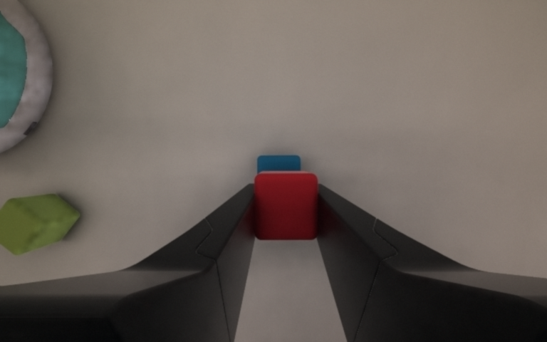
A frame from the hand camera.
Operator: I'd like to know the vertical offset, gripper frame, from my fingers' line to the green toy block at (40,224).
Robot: 3.1 centimetres down
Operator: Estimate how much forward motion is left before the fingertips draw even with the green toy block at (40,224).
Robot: 1.5 centimetres
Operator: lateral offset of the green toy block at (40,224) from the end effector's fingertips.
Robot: 14.3 centimetres to the left
